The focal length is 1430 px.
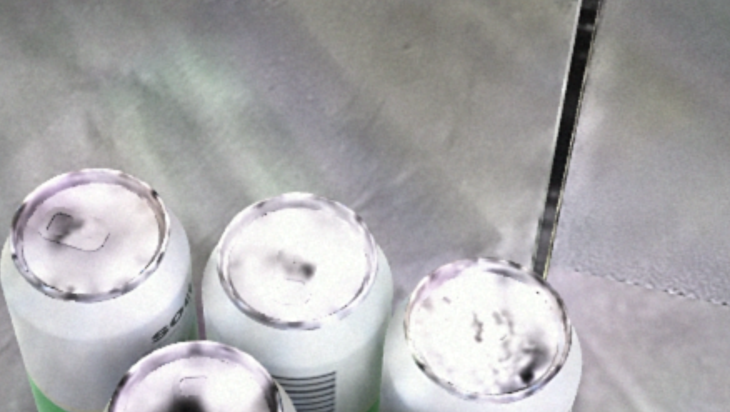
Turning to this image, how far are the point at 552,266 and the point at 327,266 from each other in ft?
0.578

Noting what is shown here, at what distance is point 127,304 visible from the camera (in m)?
0.476

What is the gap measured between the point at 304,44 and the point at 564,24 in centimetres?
13.2

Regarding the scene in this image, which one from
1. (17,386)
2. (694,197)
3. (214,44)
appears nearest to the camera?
(17,386)

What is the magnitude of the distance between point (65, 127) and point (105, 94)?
0.027 m

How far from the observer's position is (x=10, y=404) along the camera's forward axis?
0.580m

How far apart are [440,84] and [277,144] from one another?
87mm

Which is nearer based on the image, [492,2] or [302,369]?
[302,369]

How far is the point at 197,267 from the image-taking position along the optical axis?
0.624 m

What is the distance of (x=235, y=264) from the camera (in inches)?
18.97

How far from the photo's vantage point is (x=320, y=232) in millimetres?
491

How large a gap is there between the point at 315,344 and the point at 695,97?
0.985 ft

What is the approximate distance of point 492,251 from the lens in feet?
2.082

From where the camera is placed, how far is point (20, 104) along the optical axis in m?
0.677

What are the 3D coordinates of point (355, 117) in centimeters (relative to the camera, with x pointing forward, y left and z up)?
(67.9, 0.4, 4.2)

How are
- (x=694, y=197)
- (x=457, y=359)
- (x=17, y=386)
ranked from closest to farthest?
(x=457, y=359), (x=17, y=386), (x=694, y=197)

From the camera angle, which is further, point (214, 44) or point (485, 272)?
point (214, 44)

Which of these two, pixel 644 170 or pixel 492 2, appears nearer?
pixel 644 170

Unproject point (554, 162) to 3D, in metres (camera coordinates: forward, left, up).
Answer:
(0.668, -0.088, 0.020)

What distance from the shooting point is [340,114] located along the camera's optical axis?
2.230ft

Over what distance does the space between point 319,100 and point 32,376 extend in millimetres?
223

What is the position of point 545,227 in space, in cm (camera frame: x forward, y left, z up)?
(64.5, -8.1, -1.0)

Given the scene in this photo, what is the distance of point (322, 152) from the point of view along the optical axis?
0.665 metres
